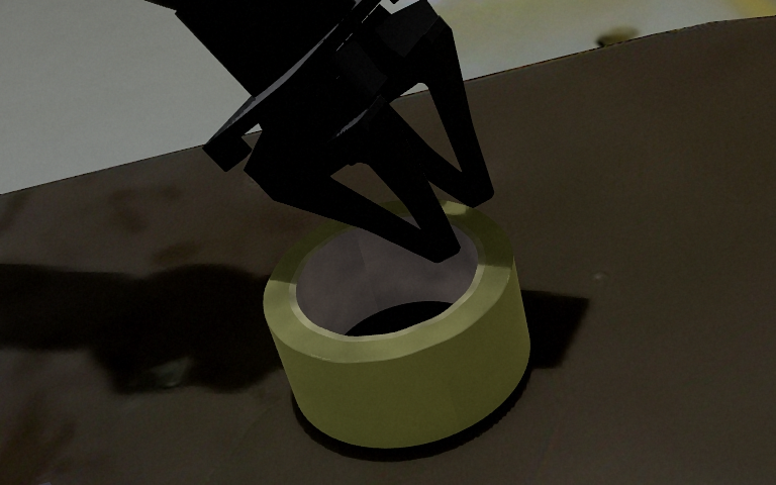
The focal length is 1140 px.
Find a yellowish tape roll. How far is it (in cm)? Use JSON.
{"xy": [486, 348], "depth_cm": 42.8}
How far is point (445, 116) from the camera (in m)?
0.476
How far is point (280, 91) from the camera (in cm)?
40.9
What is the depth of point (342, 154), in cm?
43.0
